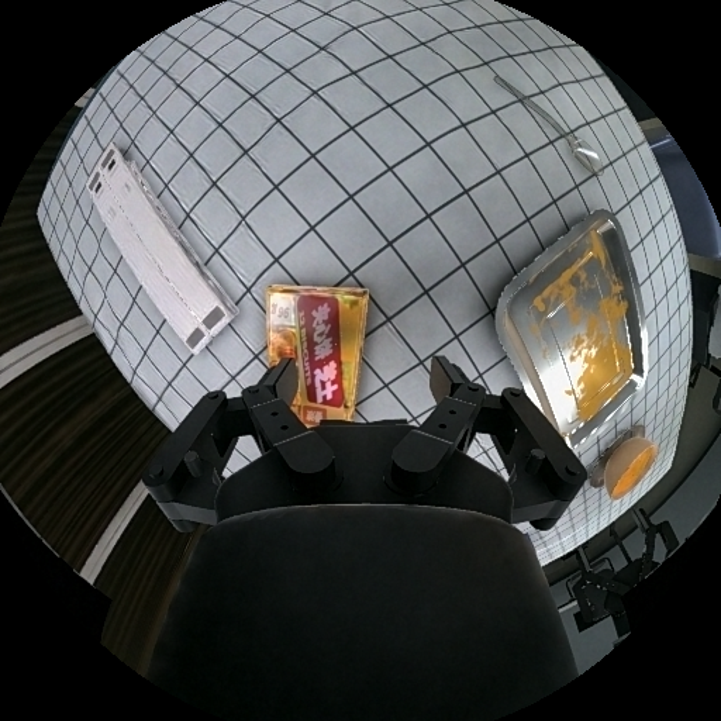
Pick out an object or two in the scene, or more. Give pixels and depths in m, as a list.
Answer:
- silver metal tray (587, 282): 0.182 m
- clear grey spoon (579, 155): 0.132 m
- long flat white block (171, 271): 0.183 m

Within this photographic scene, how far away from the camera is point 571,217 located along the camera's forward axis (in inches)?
6.41

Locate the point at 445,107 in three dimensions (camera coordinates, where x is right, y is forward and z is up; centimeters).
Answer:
(6.7, 13.3, 19.9)

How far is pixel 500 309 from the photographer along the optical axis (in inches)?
7.23

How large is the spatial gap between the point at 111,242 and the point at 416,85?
33.3 cm

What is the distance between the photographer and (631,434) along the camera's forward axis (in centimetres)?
26.3

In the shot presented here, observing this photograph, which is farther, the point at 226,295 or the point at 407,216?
the point at 226,295

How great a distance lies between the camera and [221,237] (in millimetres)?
187

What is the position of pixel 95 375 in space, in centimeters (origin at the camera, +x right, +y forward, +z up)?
(-60.2, 38.4, -3.4)

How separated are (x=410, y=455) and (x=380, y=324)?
0.16 m

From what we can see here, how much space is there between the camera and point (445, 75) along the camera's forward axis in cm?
11.7

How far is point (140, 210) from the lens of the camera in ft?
0.51

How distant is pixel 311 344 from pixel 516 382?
19.8 centimetres

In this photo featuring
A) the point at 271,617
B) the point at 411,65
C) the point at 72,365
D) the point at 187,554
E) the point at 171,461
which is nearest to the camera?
the point at 271,617

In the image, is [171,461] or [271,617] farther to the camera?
[171,461]

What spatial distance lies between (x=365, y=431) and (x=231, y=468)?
0.29 meters

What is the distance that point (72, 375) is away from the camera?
1.028 feet

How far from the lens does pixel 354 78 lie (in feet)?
0.41
